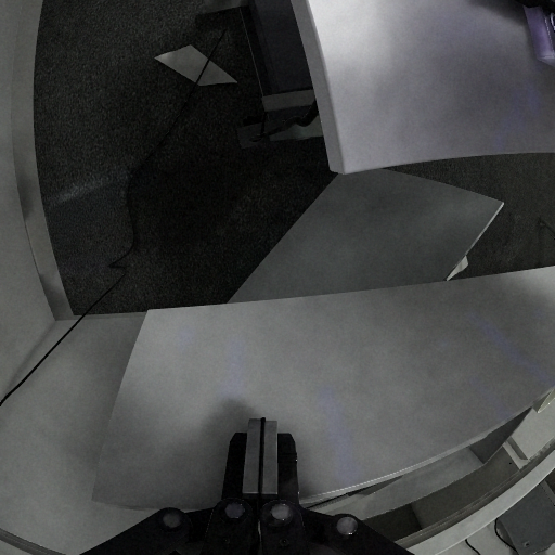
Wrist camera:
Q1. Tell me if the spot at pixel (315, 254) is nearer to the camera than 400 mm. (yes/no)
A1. no

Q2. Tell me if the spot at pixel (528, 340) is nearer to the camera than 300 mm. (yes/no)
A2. yes

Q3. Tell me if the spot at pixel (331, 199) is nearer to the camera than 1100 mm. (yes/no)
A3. yes

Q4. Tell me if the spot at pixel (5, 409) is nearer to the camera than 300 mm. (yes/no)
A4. no

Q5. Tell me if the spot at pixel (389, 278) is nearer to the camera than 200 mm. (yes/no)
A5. no

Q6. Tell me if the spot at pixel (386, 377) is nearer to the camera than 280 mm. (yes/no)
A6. yes

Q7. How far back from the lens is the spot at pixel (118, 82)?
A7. 604 mm

